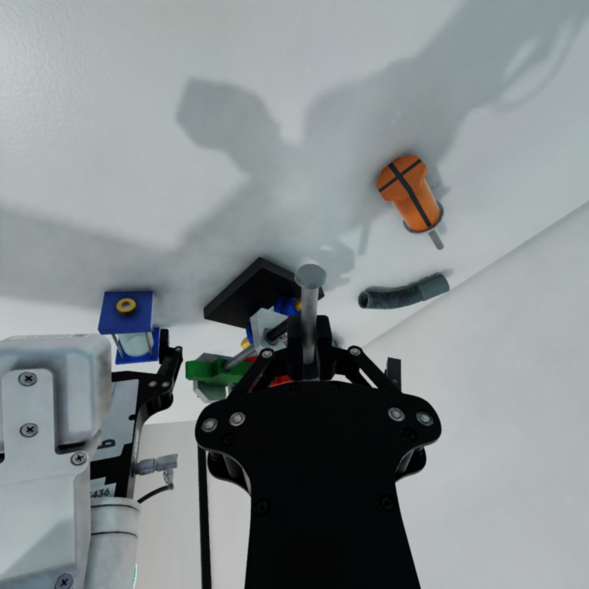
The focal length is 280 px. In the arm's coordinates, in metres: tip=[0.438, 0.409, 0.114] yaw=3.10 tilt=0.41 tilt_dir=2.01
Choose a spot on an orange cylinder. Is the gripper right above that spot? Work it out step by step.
Orange cylinder: pixel (411, 200)
Where the gripper would land: (268, 188)
Gap right in the picture ≈ 0.118 m
Gap up in the picture ≈ -0.008 m
Picture right, in the arm's axes = (cos(yaw), sin(yaw)) = (cos(3.10), sin(3.10)) = (-0.999, 0.042)
Picture up, in the arm's axes = (-sin(yaw), cos(yaw)) = (-0.042, -0.999)
Move = gap right × picture right + gap up × picture up = 0.118 × (-0.999, 0.042) + (-0.008) × (-0.042, -0.999) = (-0.118, 0.013) m
Target = tip + move = (0.438, 0.409) + (-0.118, 0.013) = (0.320, 0.422) m
Distance to move = √((-0.118)² + 0.013²) = 0.119 m
Lined up (within 0.02 m)? 0.119 ≥ 0.02, so no
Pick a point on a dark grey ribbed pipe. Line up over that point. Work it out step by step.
Dark grey ribbed pipe: pixel (417, 292)
Where the gripper would land: (268, 188)
Gap right in the picture ≈ 0.206 m
Gap up in the picture ≈ -0.201 m
Picture right, in the arm's axes = (cos(yaw), sin(yaw)) = (cos(3.10), sin(3.10)) = (-0.999, 0.042)
Picture up, in the arm's axes = (-sin(yaw), cos(yaw)) = (-0.042, -0.999)
Move = gap right × picture right + gap up × picture up = 0.206 × (-0.999, 0.042) + (-0.201) × (-0.042, -0.999) = (-0.197, 0.209) m
Target = tip + move = (0.438, 0.409) + (-0.197, 0.209) = (0.241, 0.618) m
Distance to move = √((-0.197)² + 0.209²) = 0.287 m
Lined up before moving (within 0.02 m)? 0.287 ≥ 0.02, so no
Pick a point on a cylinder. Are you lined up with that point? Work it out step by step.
Cylinder: pixel (122, 320)
Where the gripper would land: (268, 188)
Gap right in the picture ≈ -0.165 m
Gap up in the picture ≈ -0.099 m
Picture right, in the arm's axes = (cos(yaw), sin(yaw)) = (cos(3.10), sin(3.10)) = (-0.999, 0.042)
Picture up, in the arm's axes = (-sin(yaw), cos(yaw)) = (-0.042, -0.999)
Move = gap right × picture right + gap up × picture up = -0.165 × (-0.999, 0.042) + (-0.099) × (-0.042, -0.999) = (0.169, 0.092) m
Target = tip + move = (0.438, 0.409) + (0.169, 0.092) = (0.607, 0.501) m
Distance to move = √(0.169² + 0.092²) = 0.192 m
Lined up (within 0.02 m)? 0.192 ≥ 0.02, so no
